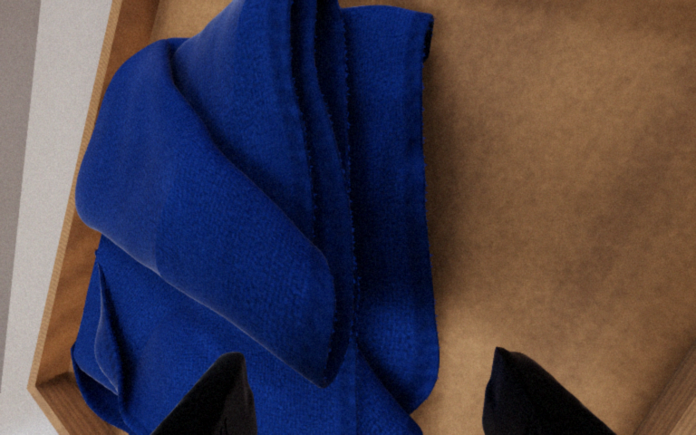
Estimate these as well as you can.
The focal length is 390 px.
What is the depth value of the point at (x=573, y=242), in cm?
Around 10.8 centimeters
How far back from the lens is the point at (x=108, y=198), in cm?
Around 14.7 centimeters
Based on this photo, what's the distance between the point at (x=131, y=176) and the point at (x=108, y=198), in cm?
Around 1.9 centimeters
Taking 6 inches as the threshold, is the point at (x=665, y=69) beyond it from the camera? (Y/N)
N
